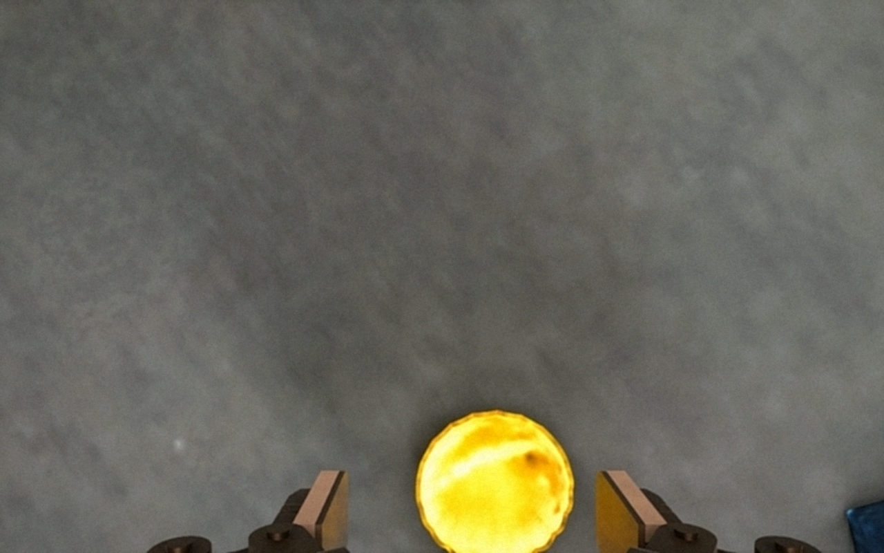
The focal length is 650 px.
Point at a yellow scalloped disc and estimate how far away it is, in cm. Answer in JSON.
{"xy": [523, 509], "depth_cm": 21.5}
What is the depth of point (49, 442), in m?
0.222
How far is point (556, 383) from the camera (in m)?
0.220
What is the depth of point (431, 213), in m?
0.219
